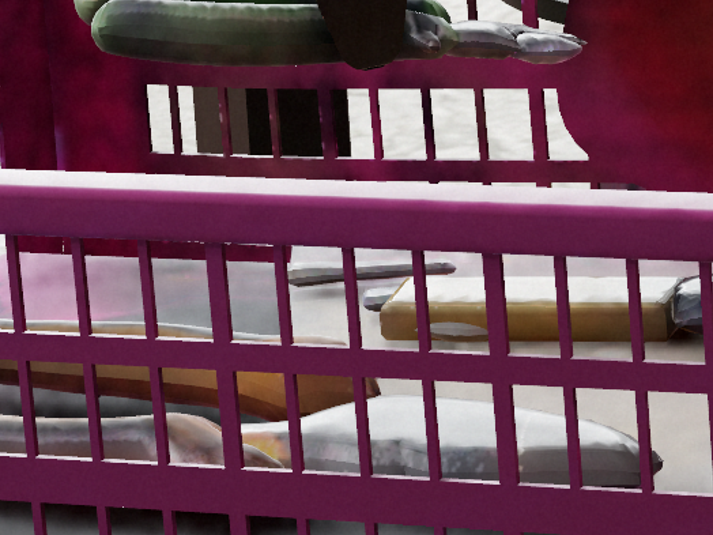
Nearer to camera: the spot at [399, 343], or the spot at [623, 229]?

The spot at [623, 229]

Given 900 millimeters, is the spot at [158, 154] nearer the camera than that? Yes or no?

No

How far away from the viewer does the spot at [135, 42] sit? (in mm)

1122 millimeters

Could you tell me how far apart the spot at [135, 42] and the spot at [234, 387] really are? (in mm)

166 millimeters

Say the depth of the spot at [683, 293]. (in mm)

1119 millimeters

How far into the scene is the spot at [234, 387], counting from the camera? (in mm)

973 millimeters

